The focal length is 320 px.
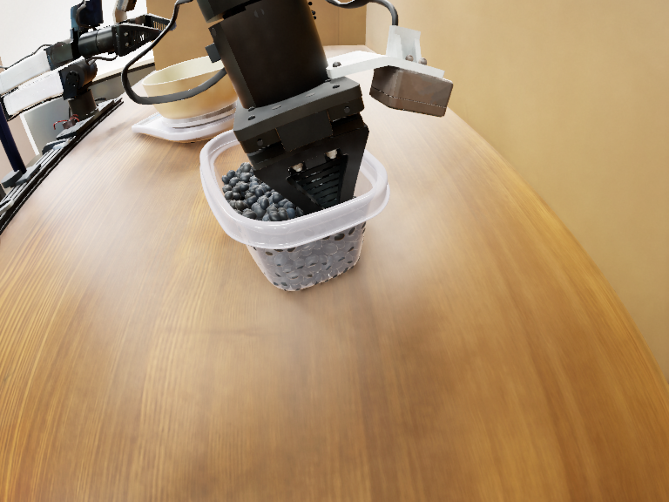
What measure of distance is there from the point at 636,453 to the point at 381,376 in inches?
7.89

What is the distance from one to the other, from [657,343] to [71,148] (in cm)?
91.4

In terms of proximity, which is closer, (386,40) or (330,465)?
(330,465)

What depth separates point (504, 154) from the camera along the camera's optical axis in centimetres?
39.0

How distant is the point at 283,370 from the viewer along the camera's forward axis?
7.55 inches

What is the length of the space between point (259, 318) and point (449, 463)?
0.15m

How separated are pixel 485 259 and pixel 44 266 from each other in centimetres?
44.9

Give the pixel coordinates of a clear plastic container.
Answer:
[316,249]

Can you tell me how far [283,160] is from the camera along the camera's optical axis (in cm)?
17.0

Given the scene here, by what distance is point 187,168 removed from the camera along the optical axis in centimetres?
37.8

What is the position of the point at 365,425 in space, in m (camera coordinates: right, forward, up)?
(0.018, 0.166, -0.099)

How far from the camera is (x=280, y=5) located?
126 mm

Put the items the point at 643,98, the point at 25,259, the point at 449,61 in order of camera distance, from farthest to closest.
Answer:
the point at 449,61 → the point at 25,259 → the point at 643,98

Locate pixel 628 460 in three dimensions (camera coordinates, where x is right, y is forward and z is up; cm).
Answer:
(19.7, 12.0, -14.0)

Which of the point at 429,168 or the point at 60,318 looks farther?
the point at 429,168

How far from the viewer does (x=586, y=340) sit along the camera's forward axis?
192mm

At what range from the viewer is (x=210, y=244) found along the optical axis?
0.28m

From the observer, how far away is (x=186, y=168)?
37.8 cm
